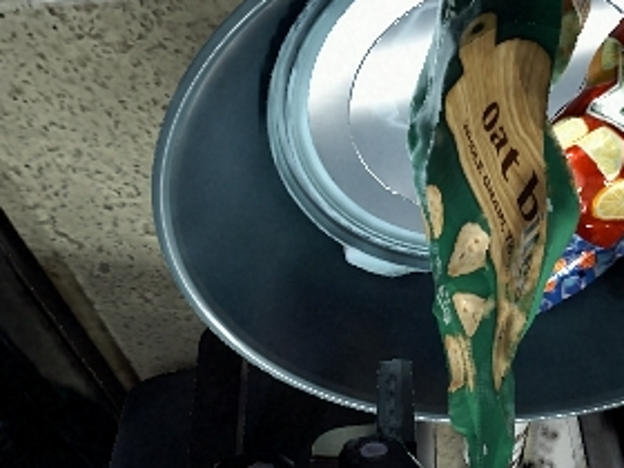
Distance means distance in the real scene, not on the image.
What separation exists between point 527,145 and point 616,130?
0.509 ft

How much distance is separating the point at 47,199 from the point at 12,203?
2.4 centimetres

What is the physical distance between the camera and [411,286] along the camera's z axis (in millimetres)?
421

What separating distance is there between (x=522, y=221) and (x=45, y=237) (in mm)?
381

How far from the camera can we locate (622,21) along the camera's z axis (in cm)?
29.8

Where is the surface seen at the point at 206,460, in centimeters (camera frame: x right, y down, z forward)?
(-6.5, 14.3, 44.9)

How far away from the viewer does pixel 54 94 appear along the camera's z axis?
0.407 m

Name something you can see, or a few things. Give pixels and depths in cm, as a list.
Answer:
- green sachet [493, 23]: 21.9 cm

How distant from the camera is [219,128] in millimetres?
315

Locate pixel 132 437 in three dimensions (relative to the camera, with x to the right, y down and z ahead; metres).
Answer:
(-0.134, 0.157, 0.550)

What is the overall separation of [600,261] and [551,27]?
0.705 ft

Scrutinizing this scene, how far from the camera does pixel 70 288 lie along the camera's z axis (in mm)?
533

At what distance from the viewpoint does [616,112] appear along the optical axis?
0.309 m

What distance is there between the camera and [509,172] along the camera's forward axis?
195 mm

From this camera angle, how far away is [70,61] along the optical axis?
0.391 m
